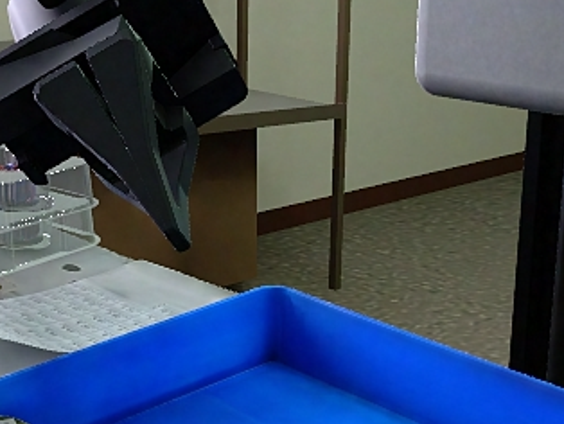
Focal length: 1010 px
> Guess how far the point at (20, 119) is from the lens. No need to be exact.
15 in.
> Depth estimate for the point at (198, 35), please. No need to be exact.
It's about 16 in away.
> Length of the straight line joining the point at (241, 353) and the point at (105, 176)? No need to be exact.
It's about 6 in.
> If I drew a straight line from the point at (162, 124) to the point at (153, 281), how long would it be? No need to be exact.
Estimated: 10 in.
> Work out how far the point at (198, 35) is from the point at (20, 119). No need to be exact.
They're about 3 in apart.
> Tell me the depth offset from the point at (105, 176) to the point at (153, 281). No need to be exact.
Looks like 9 in.
